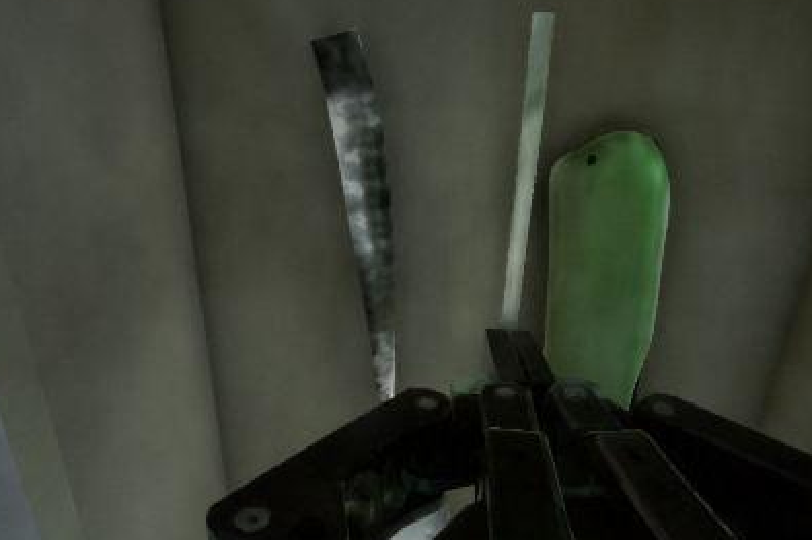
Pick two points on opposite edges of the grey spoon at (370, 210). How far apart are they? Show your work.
Physical span ≈ 9.5 cm
Edges: (337, 33), (394, 338)
Span in pixels = sqrt((394 - 337)^2 + (338 - 33)^2) = 310 px
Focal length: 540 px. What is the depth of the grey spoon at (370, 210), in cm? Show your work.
Distance from the camera = focal length * physical span / span in pixels = 540 * 9.5 / 310 = 16.5 cm
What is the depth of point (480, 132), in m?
0.188
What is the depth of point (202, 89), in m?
0.181
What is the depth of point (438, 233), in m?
0.202
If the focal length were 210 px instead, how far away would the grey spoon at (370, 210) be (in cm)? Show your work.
Distance from the camera = focal length * physical span / span in pixels = 210 * 9.5 / 310 = 6.4 cm
